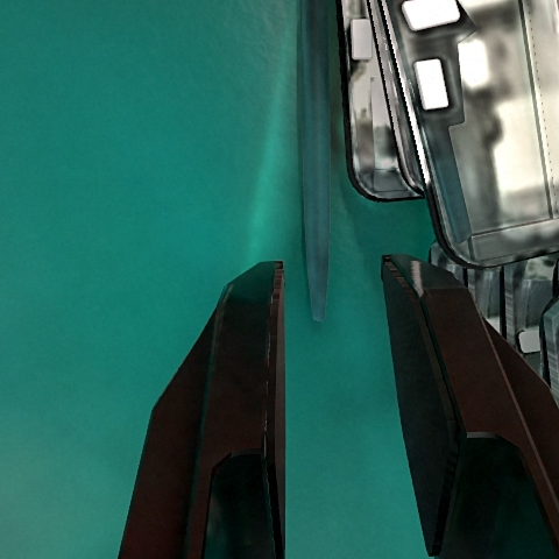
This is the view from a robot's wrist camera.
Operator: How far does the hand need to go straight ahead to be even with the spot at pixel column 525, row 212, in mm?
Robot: 6mm
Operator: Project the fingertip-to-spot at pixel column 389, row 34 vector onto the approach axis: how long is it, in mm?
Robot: 19mm
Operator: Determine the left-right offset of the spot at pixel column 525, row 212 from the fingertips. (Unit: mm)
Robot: 38mm right
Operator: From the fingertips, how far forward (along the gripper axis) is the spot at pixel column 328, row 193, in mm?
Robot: 34mm
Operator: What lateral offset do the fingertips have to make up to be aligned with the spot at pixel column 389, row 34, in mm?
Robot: 10mm right
